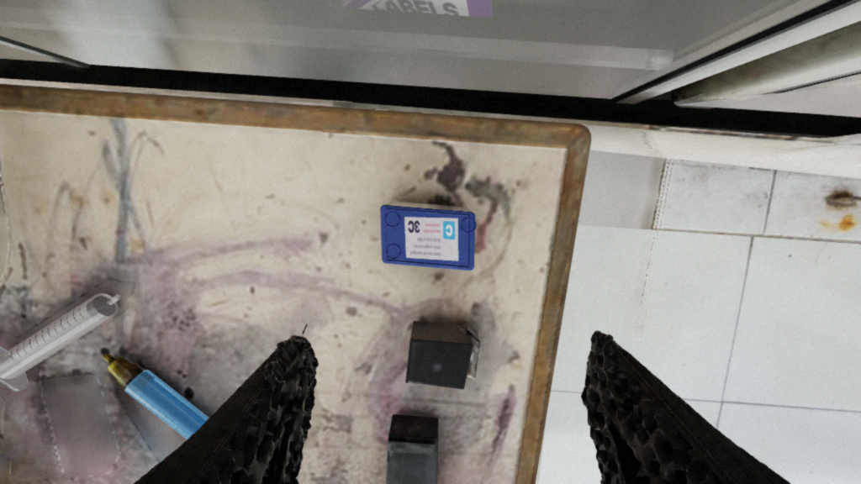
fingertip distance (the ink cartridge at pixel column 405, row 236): 9.7 centimeters
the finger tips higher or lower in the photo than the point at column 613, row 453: higher
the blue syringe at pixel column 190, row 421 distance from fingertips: 21.3 centimeters
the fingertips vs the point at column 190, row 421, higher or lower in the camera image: higher
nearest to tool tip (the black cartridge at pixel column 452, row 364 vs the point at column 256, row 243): the black cartridge at pixel column 452, row 364
